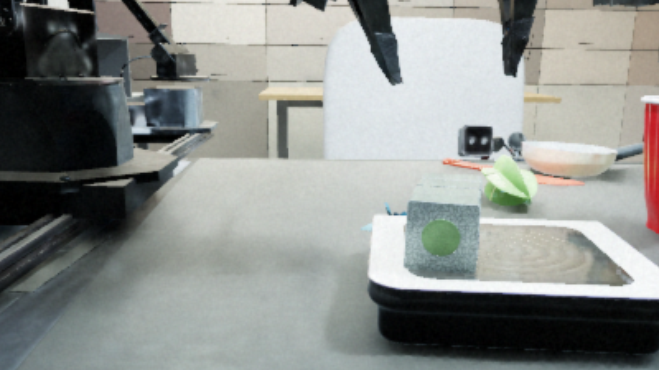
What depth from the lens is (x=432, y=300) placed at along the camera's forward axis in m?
0.294

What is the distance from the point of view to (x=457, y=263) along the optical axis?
1.032ft

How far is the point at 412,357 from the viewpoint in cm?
29.7

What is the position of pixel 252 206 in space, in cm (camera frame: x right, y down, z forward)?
(-7.4, 2.1, 60.6)

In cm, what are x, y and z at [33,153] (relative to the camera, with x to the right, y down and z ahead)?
(-23.9, -2.5, 50.9)

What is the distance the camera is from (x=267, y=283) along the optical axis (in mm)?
396

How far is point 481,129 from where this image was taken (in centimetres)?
89.1

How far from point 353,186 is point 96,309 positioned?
1.295 ft

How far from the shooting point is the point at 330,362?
0.291 metres

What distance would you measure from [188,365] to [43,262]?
204mm

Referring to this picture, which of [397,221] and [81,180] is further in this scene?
[81,180]

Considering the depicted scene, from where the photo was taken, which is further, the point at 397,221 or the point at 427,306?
the point at 397,221

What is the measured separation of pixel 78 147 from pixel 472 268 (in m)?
0.357

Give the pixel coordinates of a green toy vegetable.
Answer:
(509, 186)

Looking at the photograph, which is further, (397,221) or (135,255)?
(135,255)

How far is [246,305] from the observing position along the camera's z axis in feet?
1.182

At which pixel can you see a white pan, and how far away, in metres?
(556,161), 0.762 metres

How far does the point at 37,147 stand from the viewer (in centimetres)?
50.8

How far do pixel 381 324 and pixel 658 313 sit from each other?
0.130m
